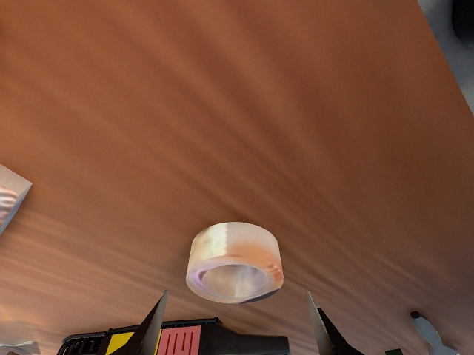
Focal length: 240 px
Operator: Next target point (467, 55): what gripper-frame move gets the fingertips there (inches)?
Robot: Right 11 in, then up 5 in, then forward 10 in.
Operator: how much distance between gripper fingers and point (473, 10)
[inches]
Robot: 14 in.
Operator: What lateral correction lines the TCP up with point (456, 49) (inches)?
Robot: Right 11 in.
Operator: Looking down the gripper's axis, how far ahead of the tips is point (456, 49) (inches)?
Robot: 10 in.
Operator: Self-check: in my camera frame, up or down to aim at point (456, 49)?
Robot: Up.
